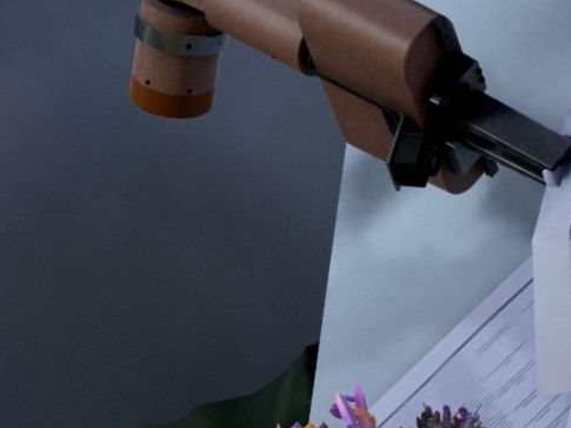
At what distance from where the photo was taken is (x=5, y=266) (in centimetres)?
254.8

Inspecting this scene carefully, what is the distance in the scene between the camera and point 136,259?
2646 mm

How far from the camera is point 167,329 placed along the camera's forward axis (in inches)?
104.48

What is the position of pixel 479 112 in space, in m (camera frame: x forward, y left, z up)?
(2.016, -0.113, 0.059)

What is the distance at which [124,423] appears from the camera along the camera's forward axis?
260.0cm

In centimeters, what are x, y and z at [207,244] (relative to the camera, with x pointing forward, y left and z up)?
(270.6, 6.1, -2.4)

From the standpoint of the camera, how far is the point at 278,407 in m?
2.254

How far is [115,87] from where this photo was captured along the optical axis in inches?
105.14

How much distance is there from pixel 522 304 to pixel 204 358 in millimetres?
637

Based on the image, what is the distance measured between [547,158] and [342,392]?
24.9cm

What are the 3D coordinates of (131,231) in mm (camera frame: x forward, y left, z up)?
(2649, 117, -13)

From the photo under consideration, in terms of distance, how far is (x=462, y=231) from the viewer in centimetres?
216.9

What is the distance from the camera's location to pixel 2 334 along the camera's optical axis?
2.532m

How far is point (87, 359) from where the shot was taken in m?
2.587
